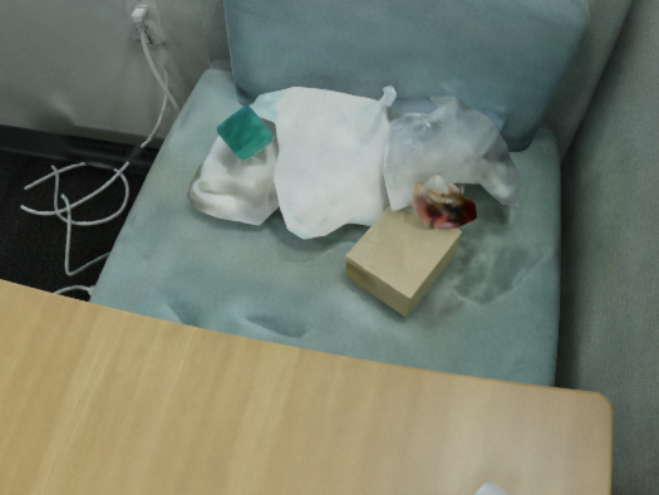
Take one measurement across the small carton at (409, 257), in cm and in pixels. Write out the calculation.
True size ≈ 10.3 cm
Endpoints: (370, 228), (436, 278)
Size in the image = √((436 - 370)² + (278 - 228)²) = 83 px
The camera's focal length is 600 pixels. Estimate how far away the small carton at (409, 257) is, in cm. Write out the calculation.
Distance from the camera = focal length · true size / size in the image = 600 · 10.3 / 83 = 74.5 cm
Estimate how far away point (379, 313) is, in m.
0.742
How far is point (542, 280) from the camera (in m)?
0.779
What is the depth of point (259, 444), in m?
0.346
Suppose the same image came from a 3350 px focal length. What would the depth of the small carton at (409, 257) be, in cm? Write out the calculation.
Distance from the camera = focal length · true size / size in the image = 3350 · 10.3 / 83 = 415.7 cm
